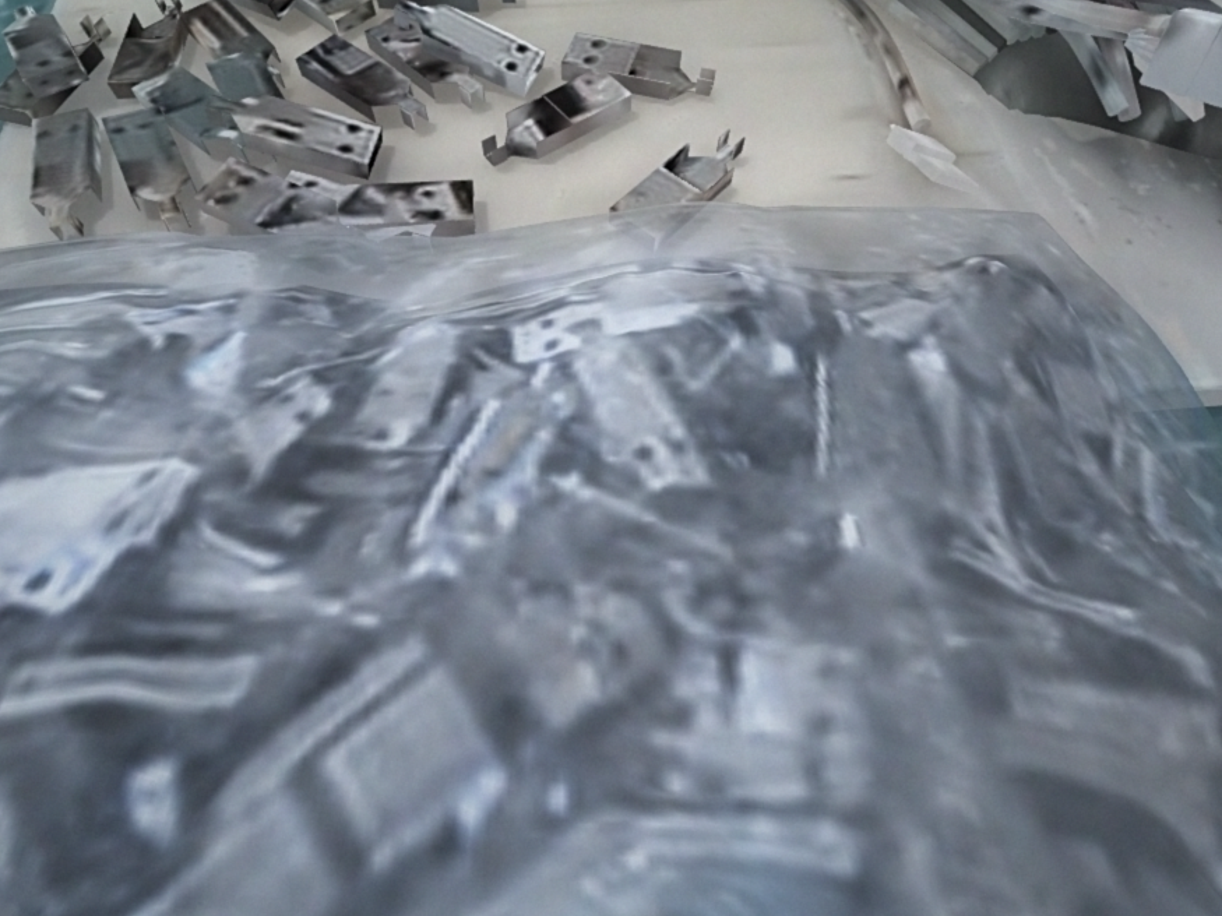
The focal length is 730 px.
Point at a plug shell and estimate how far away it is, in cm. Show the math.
Pixel: (152, 147)
Opposite edges: (124, 181), (182, 157)
Size in pixels = √((182 - 124)² + (181 - 157)²) = 63 px
Physical size ≈ 1.3 cm
Distance from the camera = focal length · physical size / size in pixels = 730 · 1.3 / 63 = 15.1 cm
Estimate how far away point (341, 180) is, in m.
0.160
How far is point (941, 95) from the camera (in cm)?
17.0
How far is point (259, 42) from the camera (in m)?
0.174
